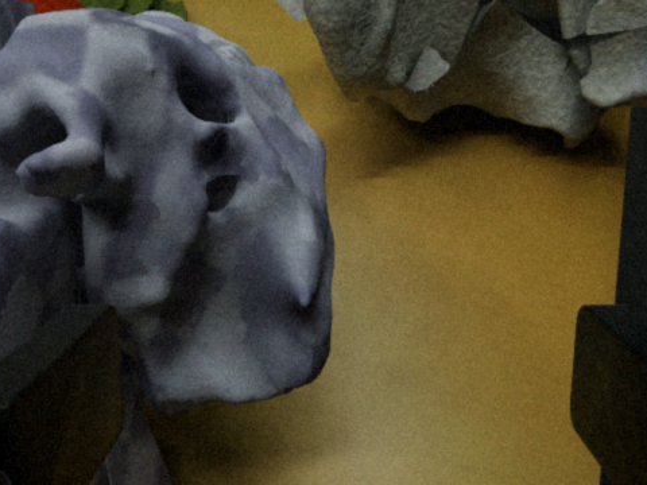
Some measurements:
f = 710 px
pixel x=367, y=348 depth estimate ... 28.9cm
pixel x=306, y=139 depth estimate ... 19.5cm
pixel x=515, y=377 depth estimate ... 28.6cm
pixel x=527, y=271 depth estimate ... 32.1cm
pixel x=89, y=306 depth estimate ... 10.9cm
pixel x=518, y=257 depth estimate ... 32.6cm
